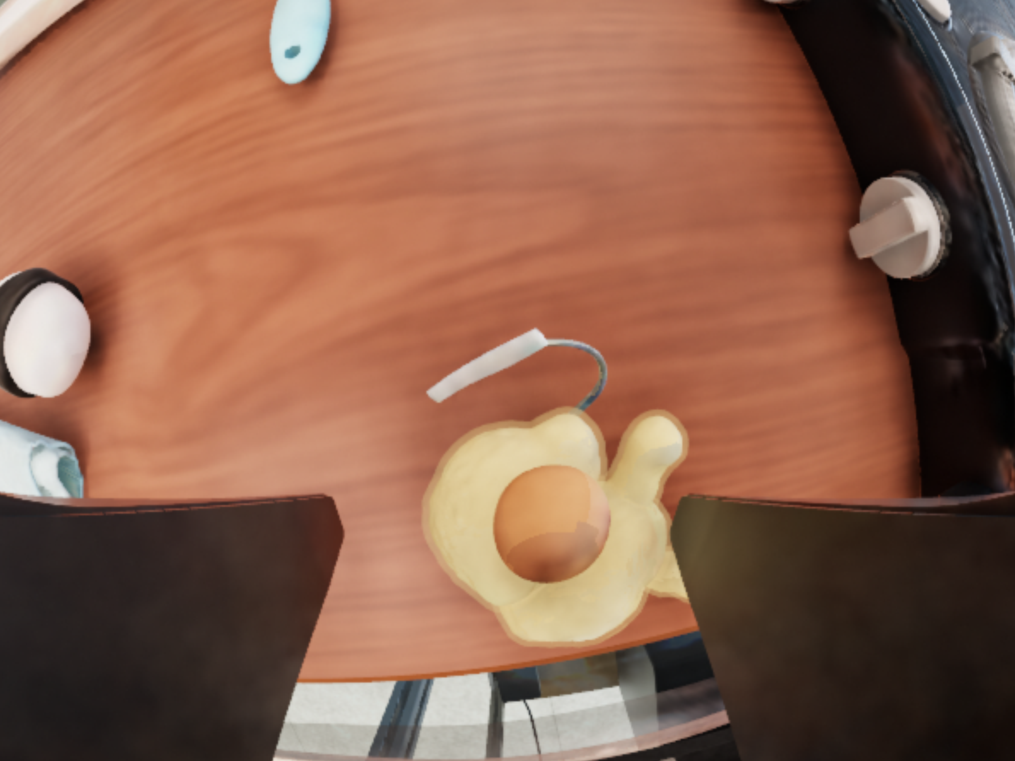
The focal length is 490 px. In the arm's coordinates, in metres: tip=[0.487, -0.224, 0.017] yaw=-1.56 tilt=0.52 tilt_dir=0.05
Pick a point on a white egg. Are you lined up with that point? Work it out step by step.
White egg: at (33, 318)
Where the gripper would land: (507, 508)
Offset right in the image: about -0.135 m
Offset up in the image: about 0.046 m
Image right, in the arm's axes = (cos(yaw), sin(yaw)) = (cos(-1.56), sin(-1.56)) = (0.011, -1.000)
Image up, in the arm's axes = (-sin(yaw), cos(yaw)) = (1.000, 0.011)
Move = offset right * image right + offset up * image up = -0.135 * (0.011, -1.000) + 0.046 * (1.000, 0.011) = (0.045, 0.136) m
Target = tip + move = (0.487, -0.224) + (0.045, 0.136) = (0.532, -0.088) m
Length of the move = sqrt(0.045^2 + 0.136^2) = 0.143 m
Lined up (within 0.02 m)? 0.143 >= 0.02, so no
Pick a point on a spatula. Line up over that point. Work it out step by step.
Spatula: at (297, 24)
Where the gripper would land: (507, 508)
Offset right in the image: about -0.062 m
Offset up in the image: about 0.133 m
Image right, in the arm's axes = (cos(yaw), sin(yaw)) = (cos(-1.56), sin(-1.56)) = (0.011, -1.000)
Image up, in the arm's axes = (-sin(yaw), cos(yaw)) = (1.000, 0.011)
Move = offset right * image right + offset up * image up = -0.062 * (0.011, -1.000) + 0.133 * (1.000, 0.011) = (0.132, 0.063) m
Target = tip + move = (0.487, -0.224) + (0.132, 0.063) = (0.619, -0.161) m
Length of the move = sqrt(0.132^2 + 0.063^2) = 0.146 m
Lined up before the move (within 0.02 m)? 0.146 >= 0.02, so no
